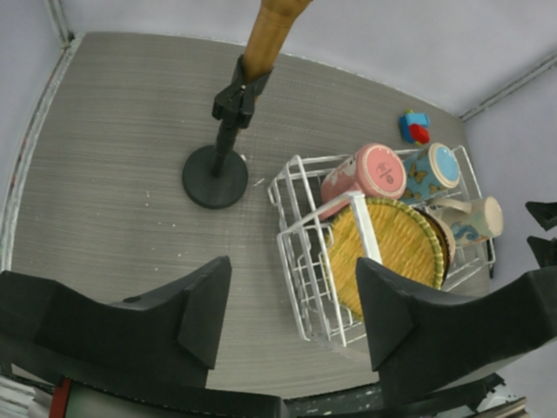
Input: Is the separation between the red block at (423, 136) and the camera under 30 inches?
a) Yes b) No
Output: a) Yes
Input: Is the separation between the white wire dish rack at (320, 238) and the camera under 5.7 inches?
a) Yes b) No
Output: b) No
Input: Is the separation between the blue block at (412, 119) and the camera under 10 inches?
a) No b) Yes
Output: a) No
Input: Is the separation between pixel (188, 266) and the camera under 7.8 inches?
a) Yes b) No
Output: b) No
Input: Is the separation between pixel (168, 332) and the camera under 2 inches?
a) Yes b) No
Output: b) No
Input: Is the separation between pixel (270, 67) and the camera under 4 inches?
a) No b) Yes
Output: a) No
